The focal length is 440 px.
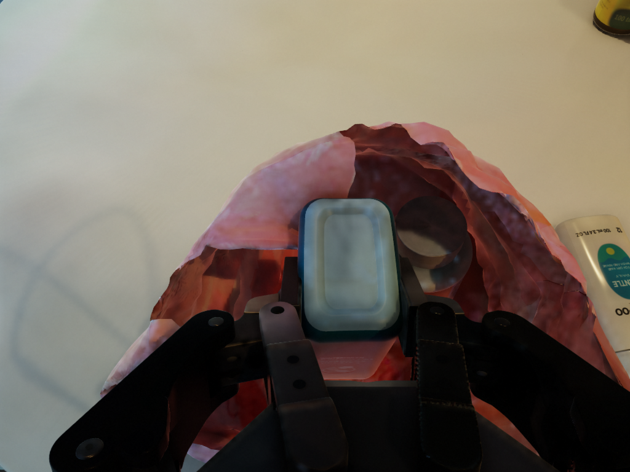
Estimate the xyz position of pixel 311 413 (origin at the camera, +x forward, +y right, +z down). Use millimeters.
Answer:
(91, -1, 37)

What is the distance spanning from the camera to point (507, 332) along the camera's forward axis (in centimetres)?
12.7

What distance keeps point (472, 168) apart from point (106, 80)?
1.451ft

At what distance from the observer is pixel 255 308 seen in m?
0.148

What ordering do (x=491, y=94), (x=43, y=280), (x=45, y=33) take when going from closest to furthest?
(x=43, y=280) < (x=491, y=94) < (x=45, y=33)

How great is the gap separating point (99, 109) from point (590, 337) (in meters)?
0.473

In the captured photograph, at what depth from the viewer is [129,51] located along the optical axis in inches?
19.64

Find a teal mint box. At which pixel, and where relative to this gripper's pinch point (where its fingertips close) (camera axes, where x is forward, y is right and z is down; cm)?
(347, 304), offset (-2.9, -0.2, 0.7)

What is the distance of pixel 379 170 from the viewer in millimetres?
348

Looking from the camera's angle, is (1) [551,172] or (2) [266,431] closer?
(2) [266,431]

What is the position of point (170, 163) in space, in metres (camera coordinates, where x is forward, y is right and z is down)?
(0.415, -0.136, -0.069)

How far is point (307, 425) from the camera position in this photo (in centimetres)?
8.8

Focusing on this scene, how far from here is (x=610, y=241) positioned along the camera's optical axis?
1.001 ft

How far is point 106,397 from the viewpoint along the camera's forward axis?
10.4 cm

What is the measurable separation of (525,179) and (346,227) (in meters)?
0.261

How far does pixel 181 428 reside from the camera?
0.381ft

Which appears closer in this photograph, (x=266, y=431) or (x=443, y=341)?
(x=266, y=431)

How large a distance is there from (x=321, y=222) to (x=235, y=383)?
0.218ft
